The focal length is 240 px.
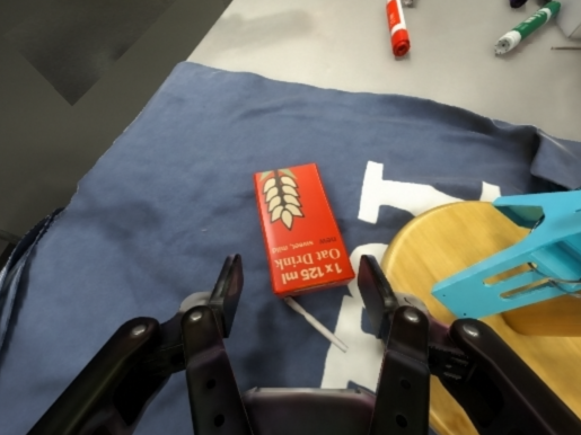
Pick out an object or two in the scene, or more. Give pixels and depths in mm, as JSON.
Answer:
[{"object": "red marker", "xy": [397, 23], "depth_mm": 276}, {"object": "drinking straw", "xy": [335, 342], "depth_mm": 147}, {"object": "green marker", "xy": [539, 19], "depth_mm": 273}, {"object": "red drink carton", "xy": [323, 252], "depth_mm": 143}]

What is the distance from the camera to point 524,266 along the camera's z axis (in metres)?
0.154

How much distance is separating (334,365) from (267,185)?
0.401 ft

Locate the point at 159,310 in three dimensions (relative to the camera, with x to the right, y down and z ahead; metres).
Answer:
(-0.089, 0.063, 0.163)

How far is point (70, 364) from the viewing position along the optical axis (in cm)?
14.9

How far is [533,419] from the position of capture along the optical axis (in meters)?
0.060

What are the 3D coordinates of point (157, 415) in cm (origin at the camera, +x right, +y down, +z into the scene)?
(-7.6, 11.3, 13.8)

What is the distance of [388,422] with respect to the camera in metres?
0.056

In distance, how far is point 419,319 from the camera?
0.086 meters

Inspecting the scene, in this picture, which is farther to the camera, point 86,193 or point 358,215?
point 86,193

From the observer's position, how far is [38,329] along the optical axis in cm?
16.0

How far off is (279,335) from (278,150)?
0.502ft

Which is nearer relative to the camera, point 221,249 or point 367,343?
point 367,343

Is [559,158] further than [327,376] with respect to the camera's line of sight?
Yes

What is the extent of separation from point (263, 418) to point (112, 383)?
0.045 m

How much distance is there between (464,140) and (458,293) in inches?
6.57

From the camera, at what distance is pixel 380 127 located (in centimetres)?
22.7

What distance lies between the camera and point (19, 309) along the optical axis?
167 millimetres
